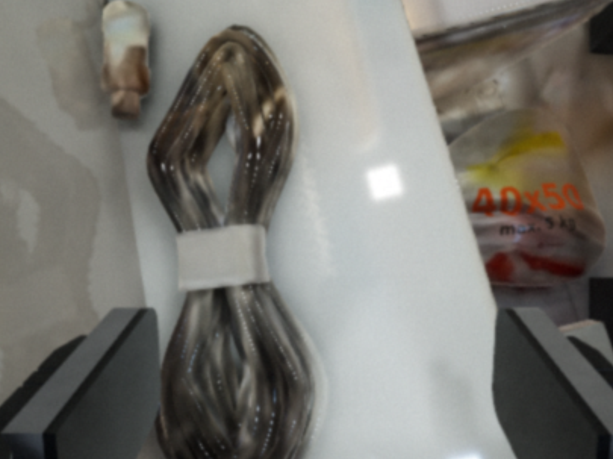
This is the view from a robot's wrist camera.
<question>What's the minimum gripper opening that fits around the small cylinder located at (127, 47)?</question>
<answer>0.6 in or so.</answer>
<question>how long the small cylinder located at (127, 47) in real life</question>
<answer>Looks like 1.9 in.</answer>
